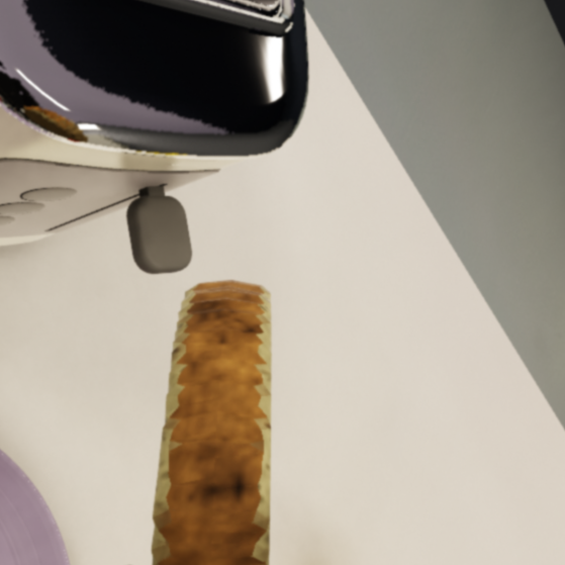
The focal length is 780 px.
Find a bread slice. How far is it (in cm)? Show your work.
Pixel: (197, 448)
Edge pixels: (161, 432), (270, 434)
Span in the image = sqrt((270 - 161)^2 + (434 - 432)^2) = 109 px
True span ≈ 2.0 cm
Distance = focal length * true span / span in the image = 780 * 2.0 / 109 = 14.3 cm
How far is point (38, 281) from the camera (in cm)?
39.1
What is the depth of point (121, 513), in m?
0.404
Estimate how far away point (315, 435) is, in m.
0.525
